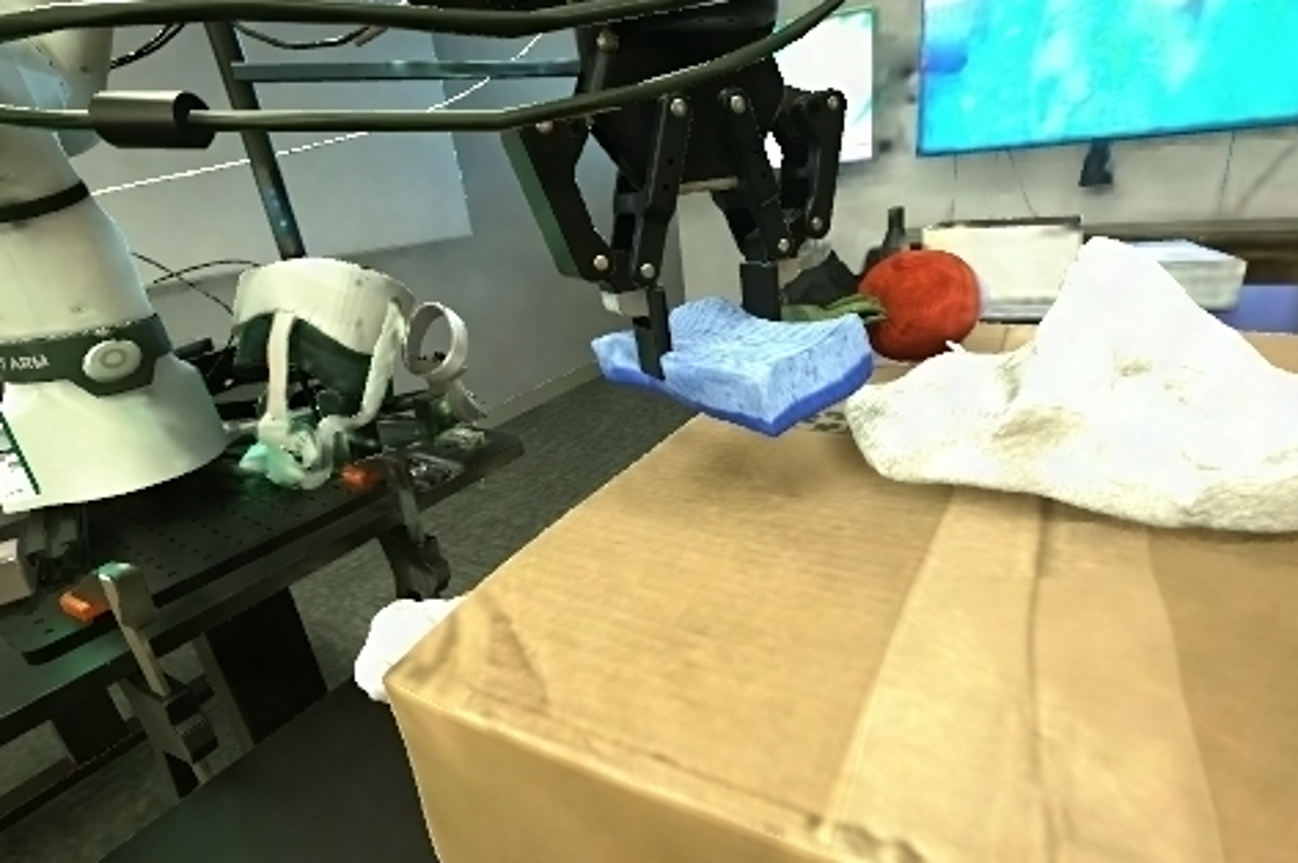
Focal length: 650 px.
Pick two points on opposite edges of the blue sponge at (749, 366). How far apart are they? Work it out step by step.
Real size ≈ 12.0 cm
Edge pixels: (594, 348), (866, 381)
Apparent size = √((866 - 594)² + (381 - 348)²) = 274 px
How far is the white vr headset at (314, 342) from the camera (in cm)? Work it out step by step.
Real size ≈ 23.6 cm
Edge pixels: (282, 486), (334, 258)
Apparent size = √((334 - 282)² + (486 - 258)²) = 234 px
Depth = focal length × real size / apparent size = 650 × 23.6 / 234 = 65.6 cm
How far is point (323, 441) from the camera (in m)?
0.679
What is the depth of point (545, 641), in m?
0.199
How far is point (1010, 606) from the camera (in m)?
0.197
